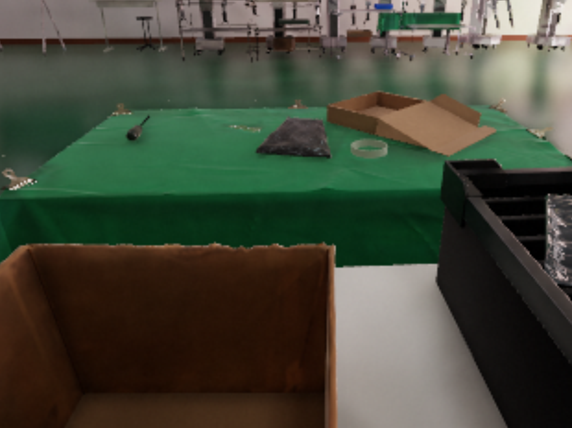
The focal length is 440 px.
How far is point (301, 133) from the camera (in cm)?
113.9
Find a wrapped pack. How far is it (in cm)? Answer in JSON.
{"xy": [307, 142], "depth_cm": 107.2}
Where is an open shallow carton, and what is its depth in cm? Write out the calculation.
Position in the image: (449, 124)
Edge pixels: (350, 98), (484, 136)
Size in the image = √((484 - 350)² + (136 - 98)²) = 139 px
True size ≈ 40.7 cm
Depth = focal length · true size / size in the image = 440 · 40.7 / 139 = 128.8 cm
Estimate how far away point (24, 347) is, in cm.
32.5
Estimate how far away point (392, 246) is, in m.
0.909
